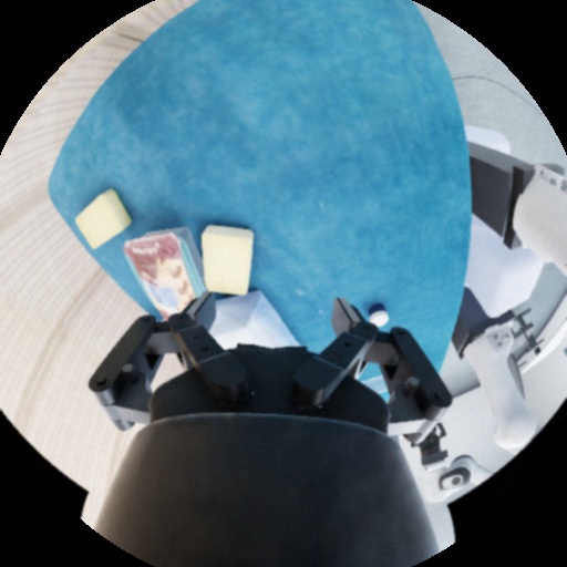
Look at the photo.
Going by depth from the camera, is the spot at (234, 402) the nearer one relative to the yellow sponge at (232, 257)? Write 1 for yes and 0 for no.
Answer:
1
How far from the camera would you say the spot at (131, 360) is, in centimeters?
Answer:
About 6.9 centimeters.
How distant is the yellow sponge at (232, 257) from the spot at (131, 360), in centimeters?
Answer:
About 23.9 centimeters.
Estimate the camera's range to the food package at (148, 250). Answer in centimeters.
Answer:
About 24.1 centimeters.
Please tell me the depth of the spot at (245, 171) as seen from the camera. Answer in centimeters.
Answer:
About 24.4 centimeters.
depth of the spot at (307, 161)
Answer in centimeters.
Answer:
About 23.4 centimeters.
